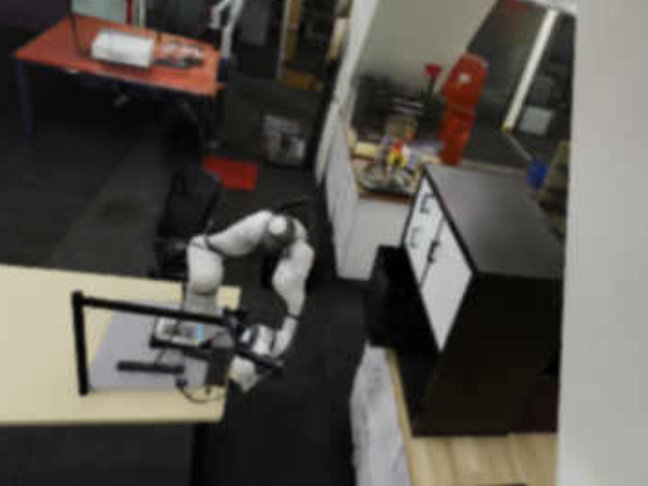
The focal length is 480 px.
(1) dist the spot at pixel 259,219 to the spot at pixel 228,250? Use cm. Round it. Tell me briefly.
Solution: The distance is about 16 cm.
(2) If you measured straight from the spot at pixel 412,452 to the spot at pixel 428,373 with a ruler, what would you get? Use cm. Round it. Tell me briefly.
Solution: Just about 35 cm.
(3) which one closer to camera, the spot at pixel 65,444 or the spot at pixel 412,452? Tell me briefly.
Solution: That's the spot at pixel 412,452.
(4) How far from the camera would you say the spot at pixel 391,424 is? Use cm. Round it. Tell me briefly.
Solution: The camera is 191 cm from the spot at pixel 391,424.
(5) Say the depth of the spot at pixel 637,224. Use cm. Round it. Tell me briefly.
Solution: It's roughly 73 cm from the lens.
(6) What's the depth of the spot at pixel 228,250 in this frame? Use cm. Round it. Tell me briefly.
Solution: 185 cm from the camera.
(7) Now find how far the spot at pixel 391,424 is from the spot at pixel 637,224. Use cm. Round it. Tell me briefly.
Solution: Around 142 cm, point to point.
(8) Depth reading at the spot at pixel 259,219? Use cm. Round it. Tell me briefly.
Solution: Approximately 183 cm.
